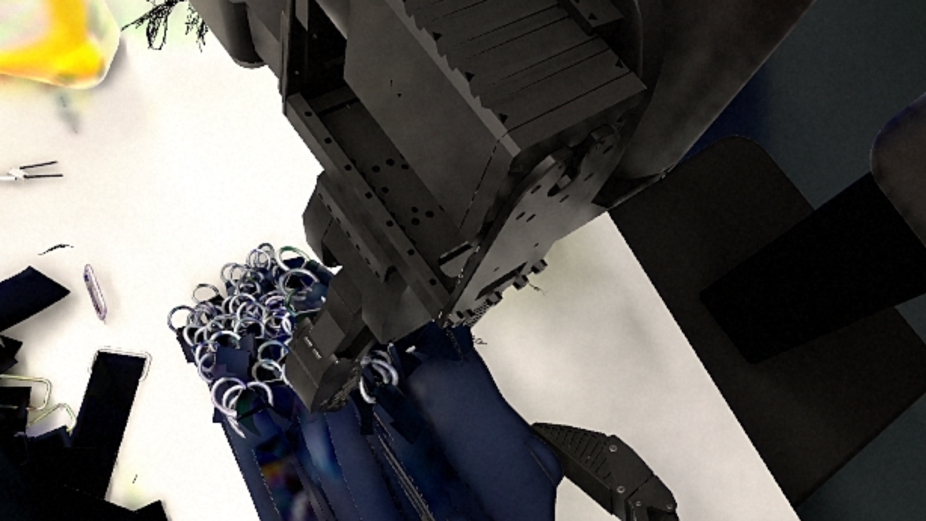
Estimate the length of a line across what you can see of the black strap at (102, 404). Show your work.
Real size ≈ 3.9 cm
Endpoints: (83, 398), (129, 414)
Size in the image = sqrt((129 - 83)^2 + (414 - 398)^2) = 49 px
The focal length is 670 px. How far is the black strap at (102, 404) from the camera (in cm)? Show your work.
Distance from the camera = focal length * real size / size in the image = 670 * 3.9 / 49 = 53.3 cm
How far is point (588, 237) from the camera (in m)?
0.660
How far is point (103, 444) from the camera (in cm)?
52.8
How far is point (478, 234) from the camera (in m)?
0.168
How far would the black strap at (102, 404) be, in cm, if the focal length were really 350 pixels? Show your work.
Distance from the camera = focal length * real size / size in the image = 350 * 3.9 / 49 = 27.9 cm
